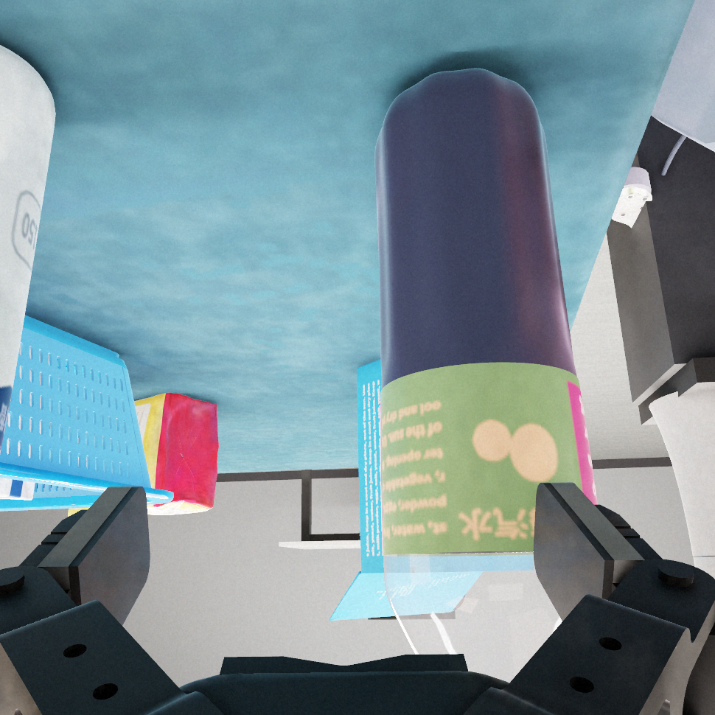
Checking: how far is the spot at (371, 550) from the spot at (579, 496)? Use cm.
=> 38.0 centimetres
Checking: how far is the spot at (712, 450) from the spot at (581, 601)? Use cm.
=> 55.5 centimetres
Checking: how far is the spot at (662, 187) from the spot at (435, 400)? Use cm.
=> 53.4 centimetres
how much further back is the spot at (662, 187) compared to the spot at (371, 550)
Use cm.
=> 12.0 centimetres
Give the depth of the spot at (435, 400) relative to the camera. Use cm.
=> 18.1 centimetres
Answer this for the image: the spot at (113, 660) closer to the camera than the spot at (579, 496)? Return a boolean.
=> true
